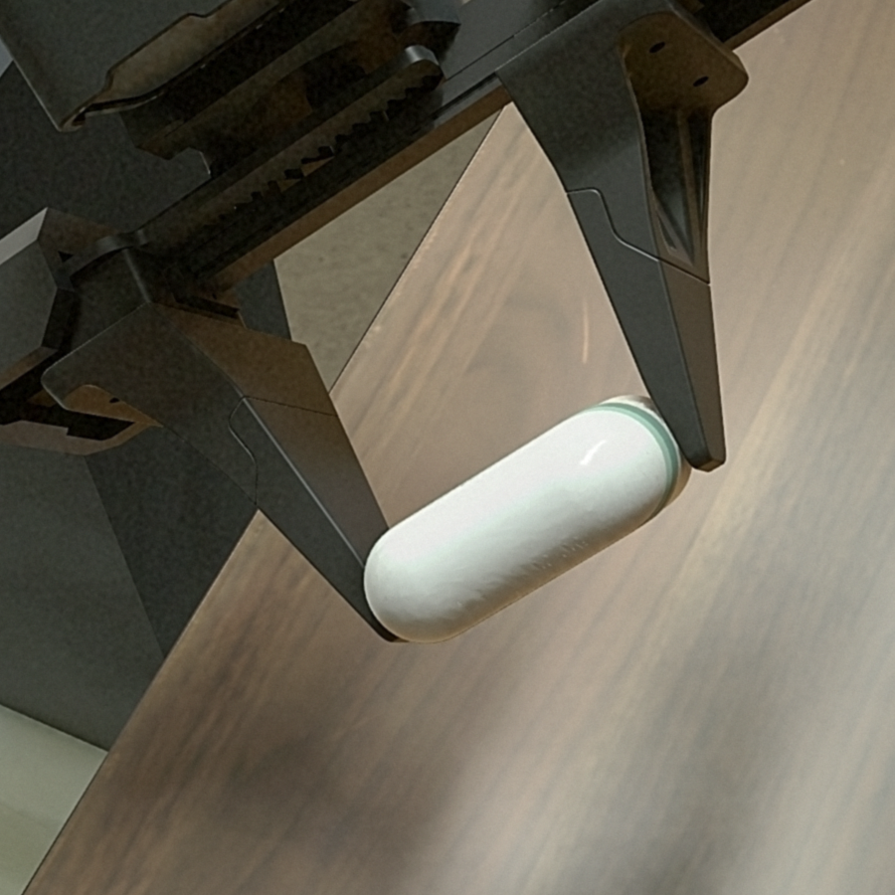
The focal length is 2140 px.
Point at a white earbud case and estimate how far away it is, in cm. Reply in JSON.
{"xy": [505, 546], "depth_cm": 35.0}
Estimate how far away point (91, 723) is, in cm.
107.0
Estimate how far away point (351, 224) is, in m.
1.75
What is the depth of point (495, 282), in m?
0.60
